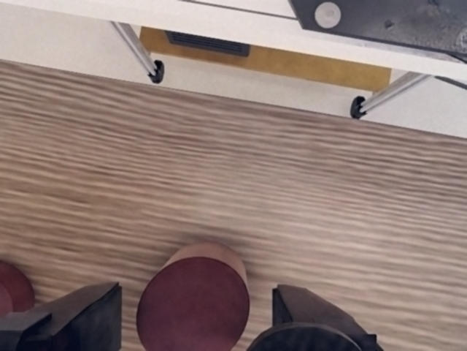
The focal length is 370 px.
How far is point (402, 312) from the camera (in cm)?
16.7
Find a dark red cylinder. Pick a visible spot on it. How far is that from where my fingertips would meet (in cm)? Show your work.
Where the fingertips would meet: at (197, 315), depth: about 12.7 cm
Dark red cylinder: at (175, 307), depth: about 12.8 cm
Forward = object depth - fingertip depth = 12.8 - 12.7 = 0.1 cm
Right of the fingertips: about -0.8 cm
Down from the fingertips: about -0.3 cm
Total distance = sqrt(forward^2 + right^2 + down^2) = sqrt(0.1^2 + (-0.8)^2 + (-0.3)^2) = 0.9 cm
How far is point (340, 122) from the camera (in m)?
0.170
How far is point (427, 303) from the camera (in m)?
0.167
